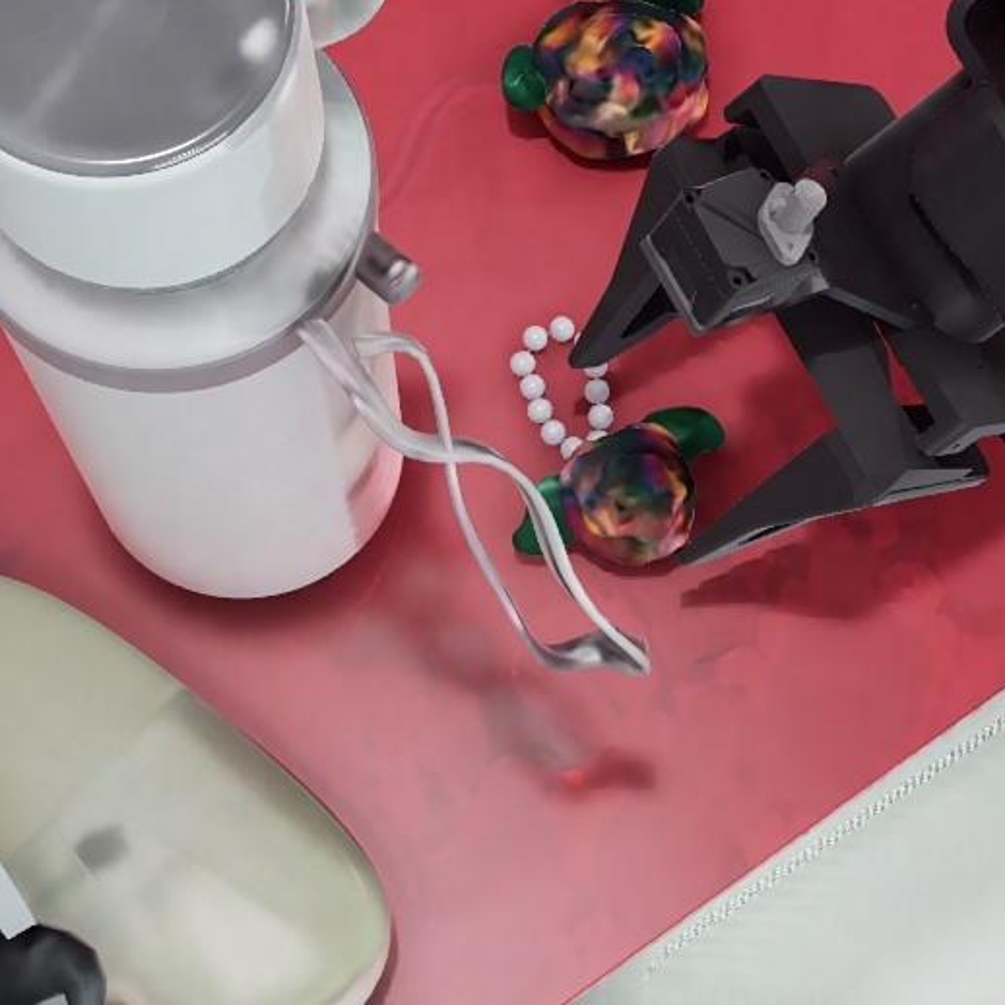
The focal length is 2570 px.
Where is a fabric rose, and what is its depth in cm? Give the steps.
Location: (596, 78)
Endpoints: (596, 0), (704, 110)
Apparent span = √((704 − 596)² + (110 − 0)²) = 154 px
True span ≈ 4.4 cm
Depth = focal length × true span ÷ apparent span = 2570 × 4.4 ÷ 154 = 73.4 cm
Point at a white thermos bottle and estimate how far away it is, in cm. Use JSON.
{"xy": [239, 369], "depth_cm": 51.6}
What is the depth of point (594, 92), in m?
0.722
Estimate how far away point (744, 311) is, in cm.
56.6
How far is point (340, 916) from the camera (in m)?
0.641
